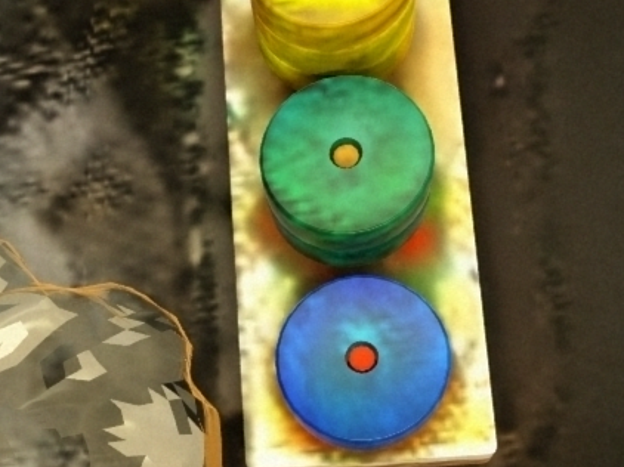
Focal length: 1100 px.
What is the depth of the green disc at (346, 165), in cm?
23.1
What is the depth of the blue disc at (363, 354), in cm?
23.3
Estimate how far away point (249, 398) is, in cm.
24.0
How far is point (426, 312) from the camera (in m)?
0.228
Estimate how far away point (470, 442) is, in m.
0.231
